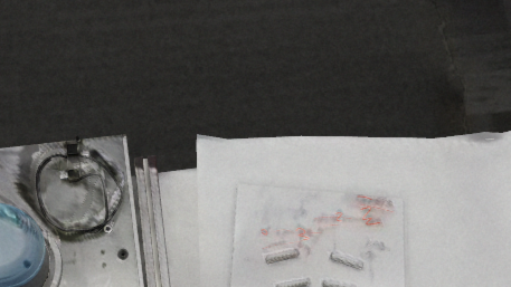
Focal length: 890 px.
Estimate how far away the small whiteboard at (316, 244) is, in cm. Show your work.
Actual size ≈ 30.2 cm
Endpoints: (233, 238), (404, 252)
Size in the image = √((404 - 233)² + (252 - 238)²) = 172 px
Depth = focal length × actual size / size in the image = 890 × 30.2 / 172 = 156.3 cm
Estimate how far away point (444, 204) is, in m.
1.619
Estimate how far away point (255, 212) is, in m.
1.582
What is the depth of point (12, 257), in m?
1.173
